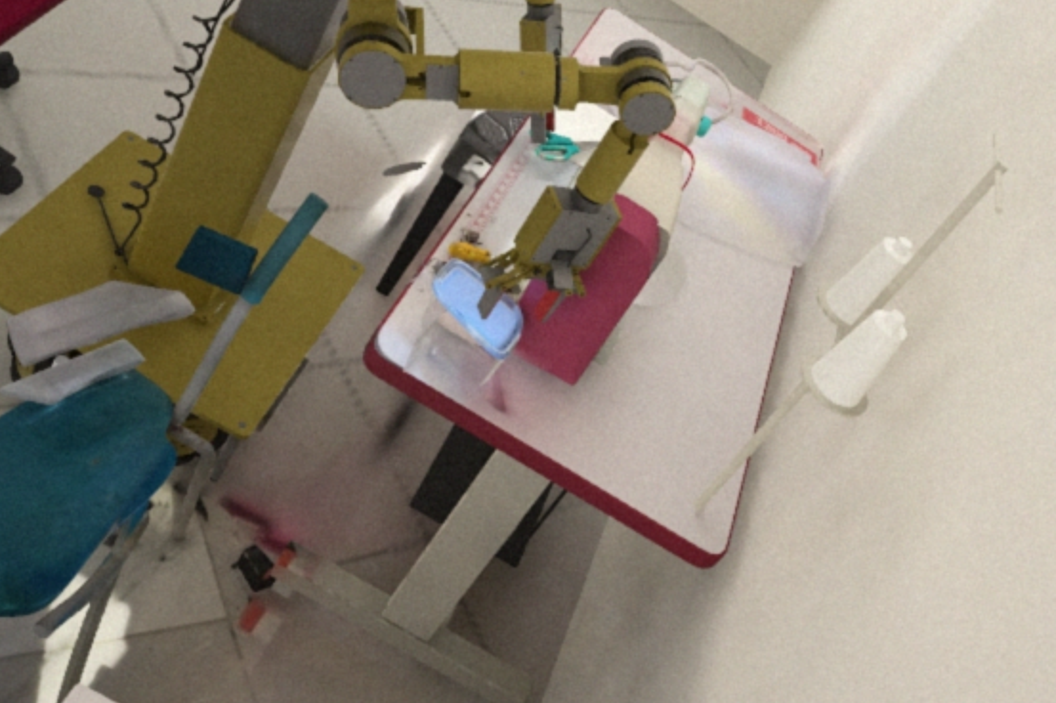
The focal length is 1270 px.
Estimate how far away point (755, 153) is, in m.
2.391
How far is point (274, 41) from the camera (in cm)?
181.3
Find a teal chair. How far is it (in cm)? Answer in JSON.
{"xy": [42, 480], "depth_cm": 162.3}
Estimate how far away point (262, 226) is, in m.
2.335
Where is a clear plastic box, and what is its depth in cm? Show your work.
Position in the image: (455, 352)
Endpoints: (423, 310), (490, 375)
Span in pixels = √((490 - 423)² + (375 - 310)²) = 93 px
Real span ≈ 12.6 cm
Depth = focal length · real span / span in pixels = 1270 · 12.6 / 93 = 172.1 cm
